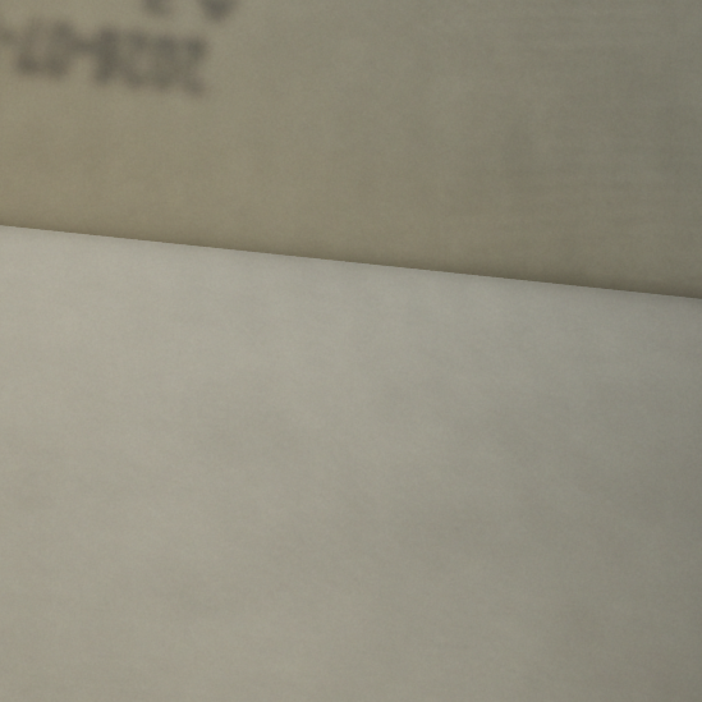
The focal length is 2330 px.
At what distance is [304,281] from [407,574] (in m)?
0.055

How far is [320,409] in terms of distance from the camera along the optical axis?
246mm

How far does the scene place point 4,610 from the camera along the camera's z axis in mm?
207

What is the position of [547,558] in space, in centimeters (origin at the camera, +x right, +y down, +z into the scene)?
(2.0, 2.1, 23.1)

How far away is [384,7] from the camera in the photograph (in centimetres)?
28.9

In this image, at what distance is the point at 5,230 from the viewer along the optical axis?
26.6 centimetres

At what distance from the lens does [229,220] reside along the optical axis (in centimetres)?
27.4

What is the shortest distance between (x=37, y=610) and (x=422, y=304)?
0.078 meters

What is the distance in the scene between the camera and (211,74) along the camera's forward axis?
0.280 meters

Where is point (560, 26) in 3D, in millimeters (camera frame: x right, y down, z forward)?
(27, -41, 295)

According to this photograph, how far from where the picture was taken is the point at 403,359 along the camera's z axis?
0.259 meters

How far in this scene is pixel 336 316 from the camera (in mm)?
264

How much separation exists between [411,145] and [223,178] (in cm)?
2.4

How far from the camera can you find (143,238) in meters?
0.270

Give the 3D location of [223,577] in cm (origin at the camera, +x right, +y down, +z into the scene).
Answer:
(-1.2, 2.1, 21.8)
